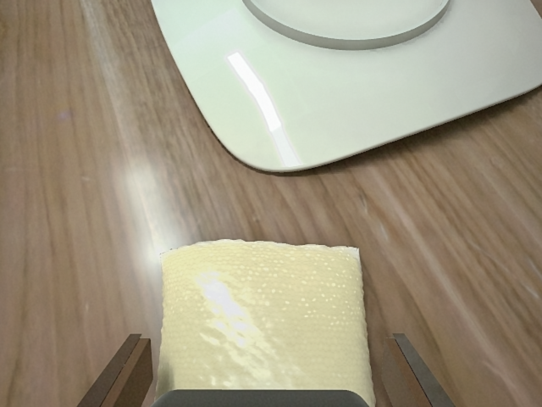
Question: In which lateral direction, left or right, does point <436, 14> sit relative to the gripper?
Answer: right

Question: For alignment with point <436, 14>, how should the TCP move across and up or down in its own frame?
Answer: right 3.4 inches, then up 5.0 inches

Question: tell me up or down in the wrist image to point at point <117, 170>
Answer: up

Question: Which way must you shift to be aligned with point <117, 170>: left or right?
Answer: left

